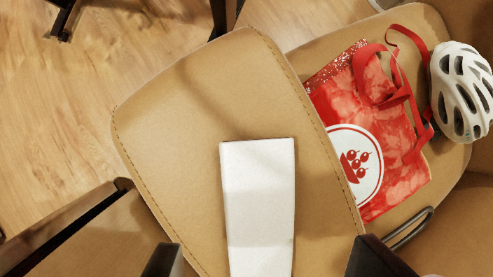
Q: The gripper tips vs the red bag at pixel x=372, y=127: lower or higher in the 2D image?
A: Lower
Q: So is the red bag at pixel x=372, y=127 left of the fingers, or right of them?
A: right
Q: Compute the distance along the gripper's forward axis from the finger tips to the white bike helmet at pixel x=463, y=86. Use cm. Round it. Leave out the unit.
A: 16
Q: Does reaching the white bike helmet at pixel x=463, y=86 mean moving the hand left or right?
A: right
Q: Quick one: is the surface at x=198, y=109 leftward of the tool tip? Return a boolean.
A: True
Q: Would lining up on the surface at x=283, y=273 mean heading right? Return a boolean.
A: True
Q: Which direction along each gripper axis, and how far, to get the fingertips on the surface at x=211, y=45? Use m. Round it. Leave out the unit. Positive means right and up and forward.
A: [-0.02, 0.08, 0.04]
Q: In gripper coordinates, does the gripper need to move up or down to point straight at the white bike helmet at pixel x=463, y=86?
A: up
